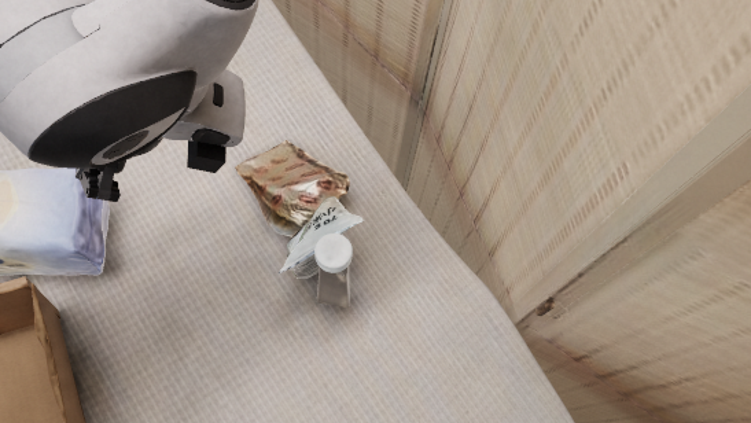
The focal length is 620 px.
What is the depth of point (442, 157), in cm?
114.7
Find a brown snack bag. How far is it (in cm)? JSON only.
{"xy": [283, 177], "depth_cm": 81.9}
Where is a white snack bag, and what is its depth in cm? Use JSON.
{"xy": [302, 245], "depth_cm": 72.8}
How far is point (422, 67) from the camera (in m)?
1.142
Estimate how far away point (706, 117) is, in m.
0.416
